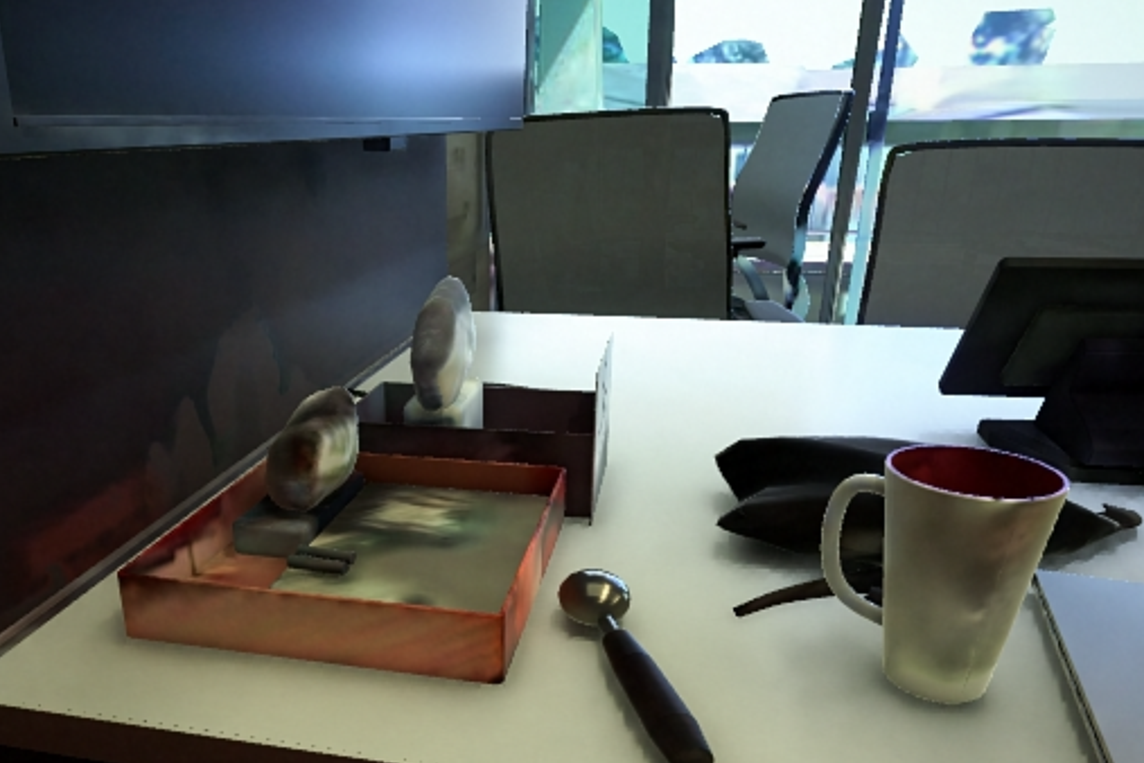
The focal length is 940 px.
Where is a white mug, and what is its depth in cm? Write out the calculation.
Location: (960, 608)
Edges: (882, 656), (969, 447)
Size in the image = √((969 − 882)² + (656 − 447)²) = 226 px
True size ≈ 12.7 cm
Distance = focal length × true size ÷ size in the image = 940 × 12.7 ÷ 226 = 52.8 cm
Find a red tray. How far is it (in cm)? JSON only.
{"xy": [204, 572], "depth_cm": 67.1}
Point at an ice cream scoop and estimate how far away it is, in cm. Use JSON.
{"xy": [655, 694], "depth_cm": 49.0}
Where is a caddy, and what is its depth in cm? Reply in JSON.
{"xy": [542, 427], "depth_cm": 87.9}
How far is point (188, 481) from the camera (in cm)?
79.4
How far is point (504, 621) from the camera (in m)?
0.526
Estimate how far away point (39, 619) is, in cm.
60.7
